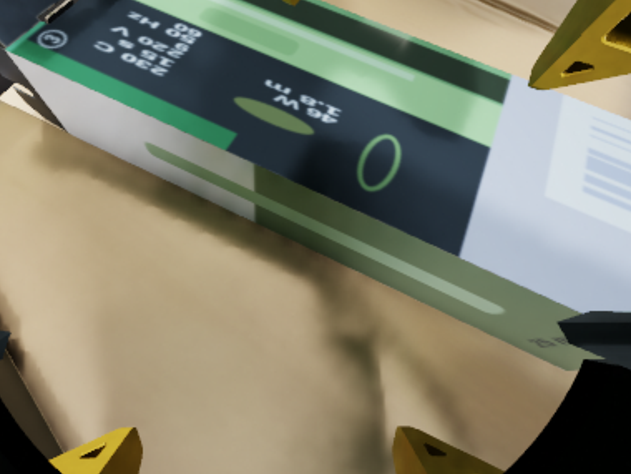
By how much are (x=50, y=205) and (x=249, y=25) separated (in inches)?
6.34

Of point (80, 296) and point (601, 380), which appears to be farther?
point (80, 296)

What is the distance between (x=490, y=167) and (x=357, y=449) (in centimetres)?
15.5

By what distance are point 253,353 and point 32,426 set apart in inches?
4.02

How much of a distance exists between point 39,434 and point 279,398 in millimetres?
109

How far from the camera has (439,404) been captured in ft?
0.57

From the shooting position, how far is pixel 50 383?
14.4 centimetres

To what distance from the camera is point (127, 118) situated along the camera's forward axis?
0.521 feet

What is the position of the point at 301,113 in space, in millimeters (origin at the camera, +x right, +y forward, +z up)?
(-9, 164, 61)

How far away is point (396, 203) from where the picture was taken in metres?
0.15

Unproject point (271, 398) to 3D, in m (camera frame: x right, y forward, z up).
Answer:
(-0.024, 0.161, -0.084)

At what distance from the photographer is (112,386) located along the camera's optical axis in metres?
0.15

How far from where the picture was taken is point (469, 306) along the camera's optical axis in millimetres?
179

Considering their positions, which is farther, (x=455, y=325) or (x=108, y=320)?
(x=455, y=325)

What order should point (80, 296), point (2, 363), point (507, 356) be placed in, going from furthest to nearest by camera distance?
1. point (507, 356)
2. point (80, 296)
3. point (2, 363)

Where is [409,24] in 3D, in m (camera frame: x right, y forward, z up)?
(0.080, 0.309, 0.190)

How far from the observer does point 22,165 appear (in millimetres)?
189

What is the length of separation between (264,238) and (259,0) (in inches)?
5.60

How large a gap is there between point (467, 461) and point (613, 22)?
109mm

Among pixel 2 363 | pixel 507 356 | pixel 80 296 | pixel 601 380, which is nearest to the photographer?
pixel 601 380

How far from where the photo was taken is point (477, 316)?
184mm

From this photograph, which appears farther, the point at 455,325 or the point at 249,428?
the point at 455,325

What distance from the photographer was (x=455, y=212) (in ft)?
0.51
